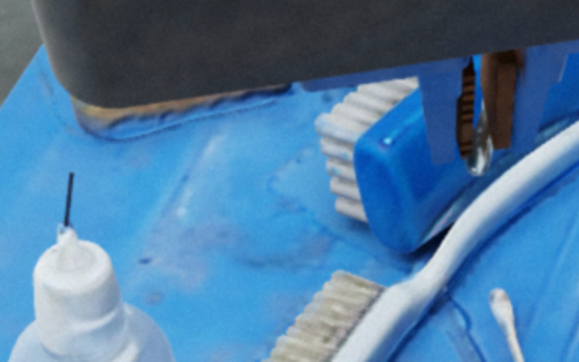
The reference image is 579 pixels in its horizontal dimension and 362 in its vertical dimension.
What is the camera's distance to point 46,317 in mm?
548

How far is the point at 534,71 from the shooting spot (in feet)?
1.529

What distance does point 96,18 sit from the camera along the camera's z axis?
0.399m

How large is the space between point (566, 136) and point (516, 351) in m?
0.064

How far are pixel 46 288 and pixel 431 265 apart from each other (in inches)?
4.82

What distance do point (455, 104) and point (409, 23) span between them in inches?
2.83

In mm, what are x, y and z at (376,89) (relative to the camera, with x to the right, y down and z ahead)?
(20, -21, 653)

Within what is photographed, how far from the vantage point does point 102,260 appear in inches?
21.52

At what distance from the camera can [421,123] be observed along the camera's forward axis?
63.8cm

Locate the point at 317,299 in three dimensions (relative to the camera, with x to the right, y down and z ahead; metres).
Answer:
(0.006, 0.026, 0.632)

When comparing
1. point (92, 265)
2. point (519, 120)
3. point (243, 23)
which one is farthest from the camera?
point (92, 265)

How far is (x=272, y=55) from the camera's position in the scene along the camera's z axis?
16.48 inches

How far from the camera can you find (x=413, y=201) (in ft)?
2.094

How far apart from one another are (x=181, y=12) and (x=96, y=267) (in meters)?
0.151

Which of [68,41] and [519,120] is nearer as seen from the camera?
[68,41]

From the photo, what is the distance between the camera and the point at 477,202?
2.136ft

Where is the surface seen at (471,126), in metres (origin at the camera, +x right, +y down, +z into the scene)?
(0.031, -0.009, 0.495)

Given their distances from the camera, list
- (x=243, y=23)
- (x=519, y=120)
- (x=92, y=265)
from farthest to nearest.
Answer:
(x=92, y=265) > (x=519, y=120) > (x=243, y=23)

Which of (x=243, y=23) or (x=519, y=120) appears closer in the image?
(x=243, y=23)

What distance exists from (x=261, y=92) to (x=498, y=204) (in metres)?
0.075

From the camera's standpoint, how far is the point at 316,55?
1.381ft

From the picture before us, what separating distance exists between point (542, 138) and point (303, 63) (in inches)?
9.80
